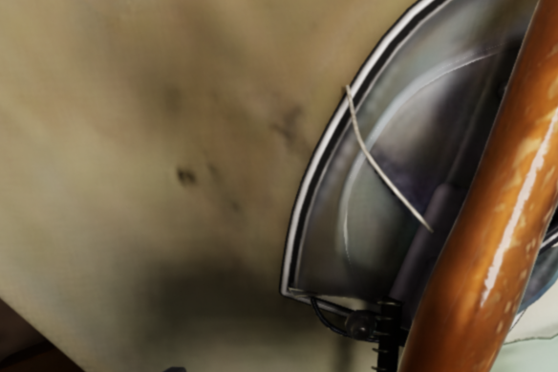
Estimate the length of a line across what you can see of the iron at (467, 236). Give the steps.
Actual size ≈ 12.5 cm
Edge pixels: (310, 157), (556, 281)
Apparent size = √((556 - 310)² + (281 - 157)²) = 275 px
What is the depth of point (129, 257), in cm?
29.2
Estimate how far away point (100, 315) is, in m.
0.30
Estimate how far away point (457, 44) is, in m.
0.22
